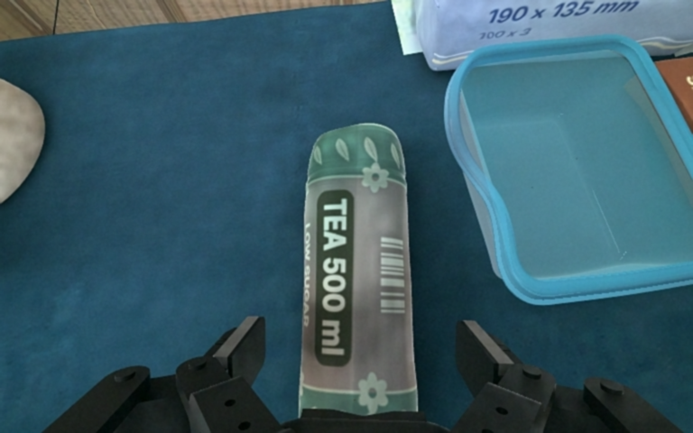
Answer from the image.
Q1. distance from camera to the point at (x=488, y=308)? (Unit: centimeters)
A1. Around 19.5 cm

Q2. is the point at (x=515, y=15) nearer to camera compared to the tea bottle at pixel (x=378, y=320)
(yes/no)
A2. No

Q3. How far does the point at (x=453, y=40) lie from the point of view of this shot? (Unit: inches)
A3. Around 8.3 in

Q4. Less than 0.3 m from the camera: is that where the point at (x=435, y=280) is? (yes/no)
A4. Yes

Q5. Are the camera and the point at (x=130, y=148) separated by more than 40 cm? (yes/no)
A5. No

